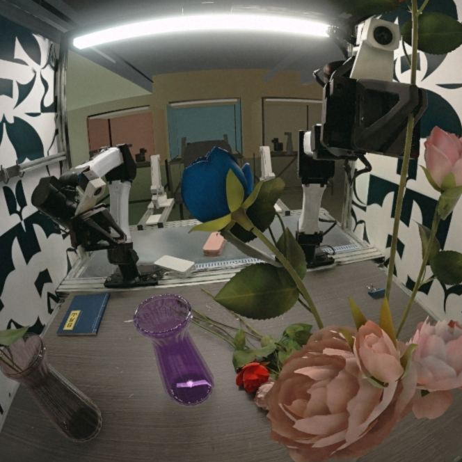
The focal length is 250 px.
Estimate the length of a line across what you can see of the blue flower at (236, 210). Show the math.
Actual span ≈ 13.1 cm
Edge pixels: (219, 147), (267, 318)
Span in pixels = √((267 − 219)² + (318 − 147)²) = 178 px
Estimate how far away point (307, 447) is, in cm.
8.1
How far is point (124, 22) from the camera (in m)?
0.635
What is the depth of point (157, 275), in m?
0.779
